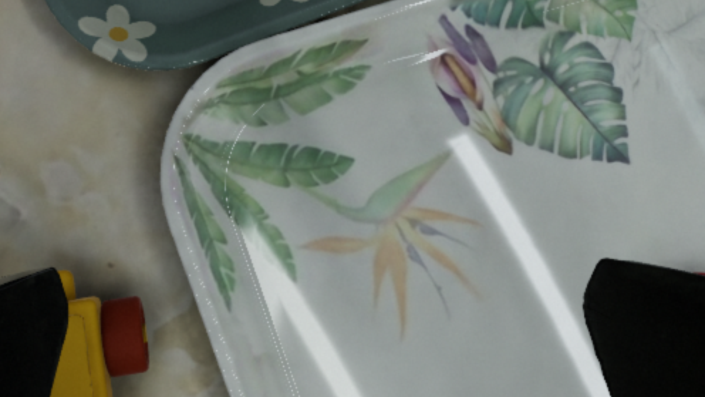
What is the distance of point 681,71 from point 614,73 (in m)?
0.03

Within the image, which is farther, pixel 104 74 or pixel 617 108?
pixel 617 108

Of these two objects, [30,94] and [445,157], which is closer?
[30,94]

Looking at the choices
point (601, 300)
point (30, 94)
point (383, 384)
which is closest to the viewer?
point (601, 300)

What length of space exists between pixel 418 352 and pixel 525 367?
0.157 feet

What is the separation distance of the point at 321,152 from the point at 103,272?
0.10 metres

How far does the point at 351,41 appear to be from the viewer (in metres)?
0.28

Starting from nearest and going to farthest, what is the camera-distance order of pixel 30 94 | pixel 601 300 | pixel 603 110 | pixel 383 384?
pixel 601 300 < pixel 30 94 < pixel 383 384 < pixel 603 110

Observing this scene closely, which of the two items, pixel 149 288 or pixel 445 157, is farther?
pixel 445 157

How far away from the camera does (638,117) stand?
319mm

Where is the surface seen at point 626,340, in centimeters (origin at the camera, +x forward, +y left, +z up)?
(11.4, -4.4, -2.3)

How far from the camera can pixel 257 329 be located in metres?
0.27

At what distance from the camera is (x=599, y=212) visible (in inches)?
12.23

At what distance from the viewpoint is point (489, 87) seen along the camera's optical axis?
0.991 feet

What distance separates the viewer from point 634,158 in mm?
317

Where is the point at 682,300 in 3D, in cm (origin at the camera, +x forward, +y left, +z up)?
(9.8, -4.5, -1.4)

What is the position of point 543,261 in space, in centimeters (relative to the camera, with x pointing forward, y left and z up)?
(30.3, -8.2, -2.7)

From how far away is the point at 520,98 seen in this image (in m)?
0.30

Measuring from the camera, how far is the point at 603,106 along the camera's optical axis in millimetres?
315

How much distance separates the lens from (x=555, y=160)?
307 mm

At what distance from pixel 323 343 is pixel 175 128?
0.10m

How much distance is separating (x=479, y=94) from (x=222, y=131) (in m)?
0.11
